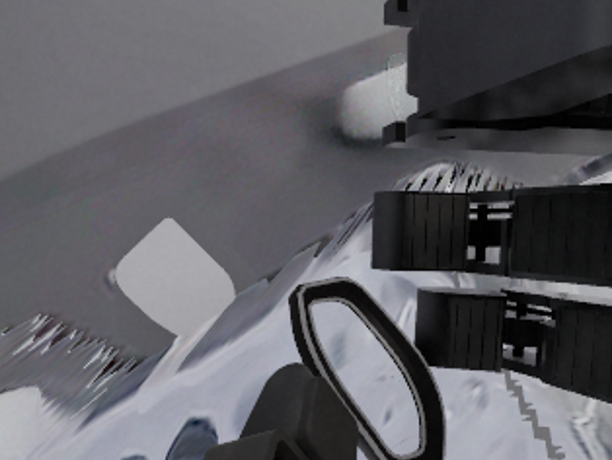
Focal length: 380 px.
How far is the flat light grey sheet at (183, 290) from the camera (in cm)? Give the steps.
True span ~ 4.2 cm
Edges: (136, 243), (210, 317)
Span in the image = sqrt((210 - 136)**2 + (317 - 243)**2) = 105 px
Depth = focal length * true span / span in the image = 380 * 4.2 / 105 = 15.2 cm
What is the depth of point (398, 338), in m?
0.11
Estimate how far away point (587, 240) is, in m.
0.09
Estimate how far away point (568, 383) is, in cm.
10.0
